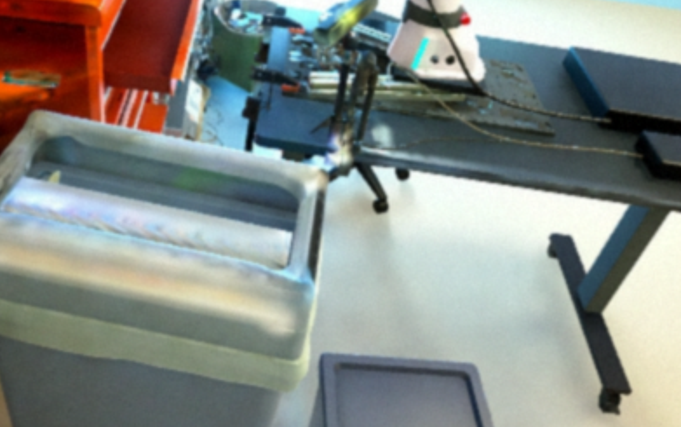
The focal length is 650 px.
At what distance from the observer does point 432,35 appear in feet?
4.545

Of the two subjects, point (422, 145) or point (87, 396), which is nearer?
point (87, 396)

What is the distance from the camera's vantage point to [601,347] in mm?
1922

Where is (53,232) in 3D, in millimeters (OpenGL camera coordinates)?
(-381, -25, -847)

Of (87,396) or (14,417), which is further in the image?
(14,417)

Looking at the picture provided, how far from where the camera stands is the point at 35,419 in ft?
3.844

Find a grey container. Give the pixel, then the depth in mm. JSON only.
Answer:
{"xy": [33, 255], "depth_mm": 857}

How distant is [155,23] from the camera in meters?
1.382

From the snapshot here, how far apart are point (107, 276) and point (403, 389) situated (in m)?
0.623

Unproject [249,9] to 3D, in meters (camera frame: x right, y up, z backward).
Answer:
(-0.401, 0.895, -2.784)

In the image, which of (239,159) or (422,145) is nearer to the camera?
(239,159)

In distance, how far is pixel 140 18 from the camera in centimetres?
138.6

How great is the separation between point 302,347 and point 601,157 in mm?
855

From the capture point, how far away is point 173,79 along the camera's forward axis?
1203 millimetres

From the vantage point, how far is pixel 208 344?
0.939m

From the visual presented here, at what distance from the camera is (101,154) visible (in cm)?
109.4

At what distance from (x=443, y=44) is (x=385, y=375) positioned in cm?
69.1

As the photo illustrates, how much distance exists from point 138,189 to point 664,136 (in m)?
1.119
